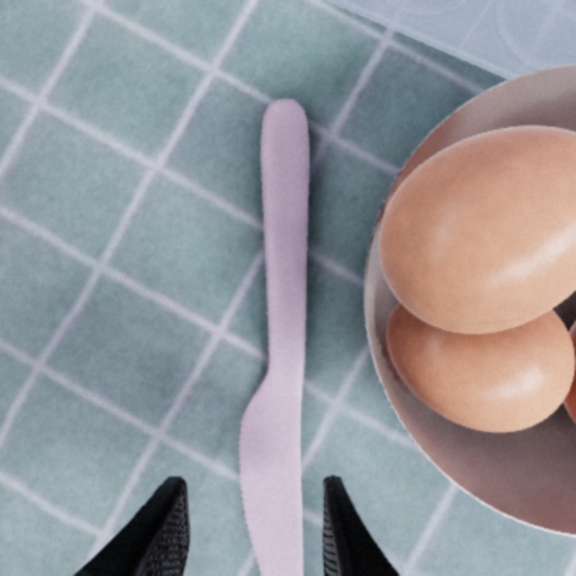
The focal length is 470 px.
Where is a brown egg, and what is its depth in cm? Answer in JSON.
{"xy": [470, 232], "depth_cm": 9.0}
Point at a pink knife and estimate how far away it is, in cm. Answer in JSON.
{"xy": [259, 442], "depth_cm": 15.9}
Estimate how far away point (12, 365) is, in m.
0.163
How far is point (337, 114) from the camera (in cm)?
16.6
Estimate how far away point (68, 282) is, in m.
0.164
